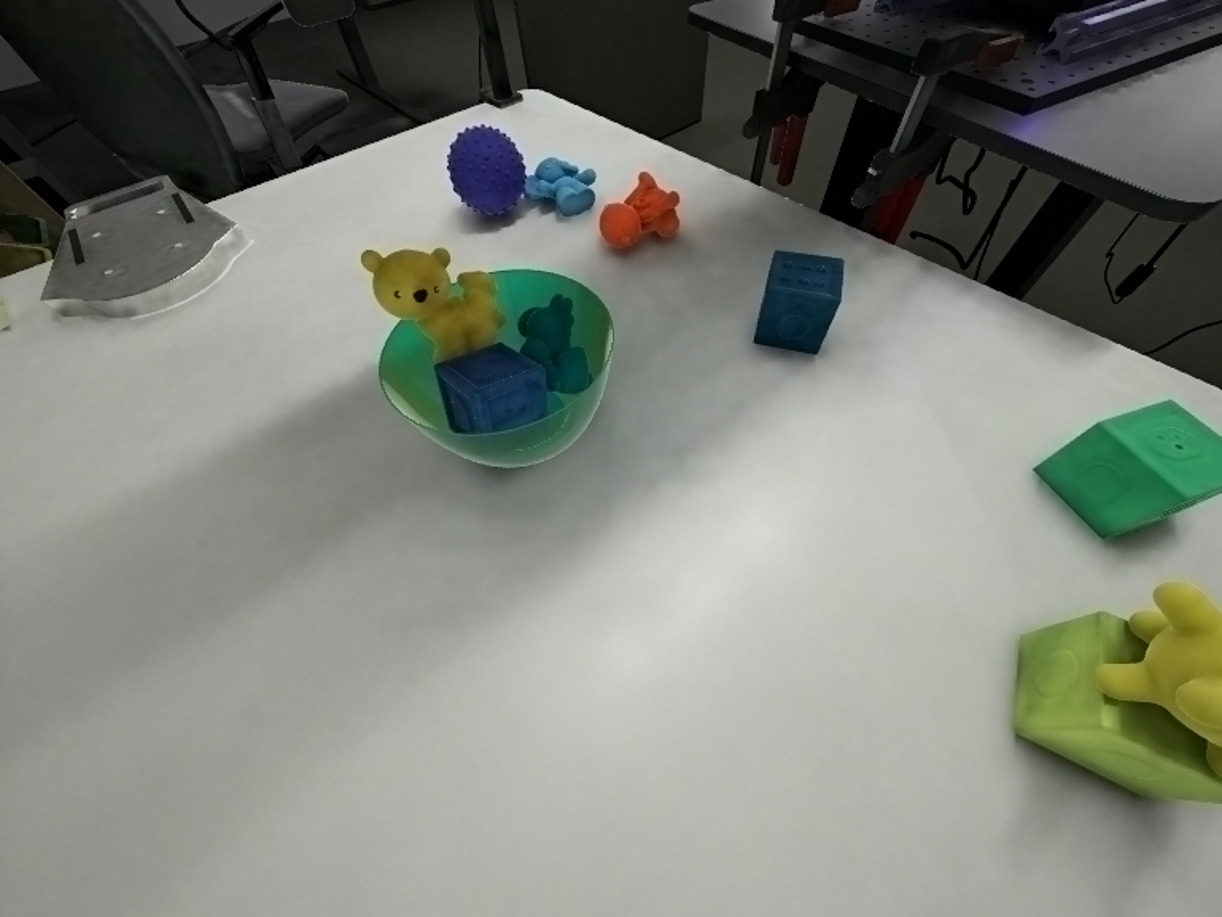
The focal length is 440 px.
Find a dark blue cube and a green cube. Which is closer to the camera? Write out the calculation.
Dark blue cube: at (804, 327), depth ~ 35.8 cm
Green cube: at (1125, 473), depth ~ 25.6 cm
Comparison: 25.6 < 35.8
Closer to the camera: green cube
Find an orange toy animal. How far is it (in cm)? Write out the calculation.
Pixel: (638, 210)
Endpoints: (612, 245), (667, 192)
Size in the image = sqrt((667 - 612)**2 + (245 - 192)**2) = 76 px
Physical size ~ 7.8 cm
Depth = focal length * physical size / size in the image = 440 * 7.8 / 76 = 45.2 cm
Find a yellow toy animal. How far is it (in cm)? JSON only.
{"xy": [433, 311], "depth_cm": 28.9}
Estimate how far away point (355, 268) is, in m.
0.485
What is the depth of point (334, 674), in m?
0.260
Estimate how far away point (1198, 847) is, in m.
0.200
